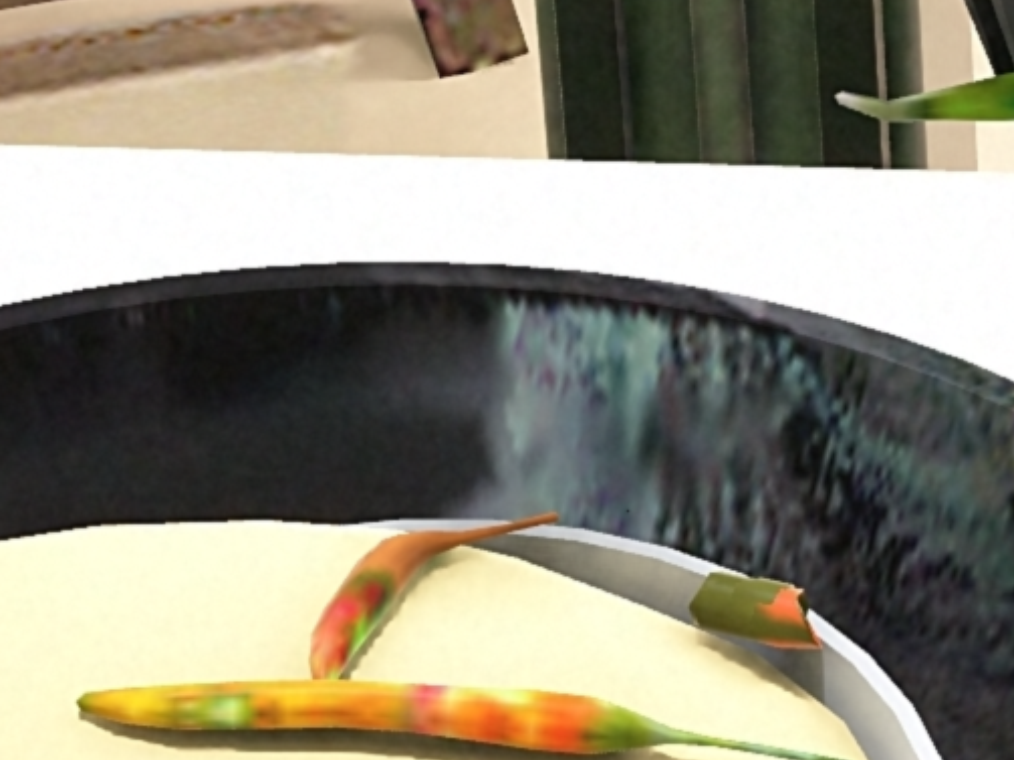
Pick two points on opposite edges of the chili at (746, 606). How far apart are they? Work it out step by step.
Real size ≈ 1.9 cm
Edge pixels: (695, 595), (808, 620)
Size in pixels = sqrt((808 - 695)^2 + (620 - 595)^2) = 116 px
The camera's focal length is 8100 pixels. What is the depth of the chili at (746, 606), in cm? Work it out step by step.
Distance = focal length * real size / size in pixels = 8100 * 1.9 / 116 = 132.7 cm
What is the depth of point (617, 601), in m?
1.247
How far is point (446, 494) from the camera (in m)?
1.328
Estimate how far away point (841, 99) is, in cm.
128.1
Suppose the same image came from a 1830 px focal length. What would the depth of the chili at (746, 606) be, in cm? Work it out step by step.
Distance = focal length * real size / size in pixels = 1830 * 1.9 / 116 = 30.0 cm
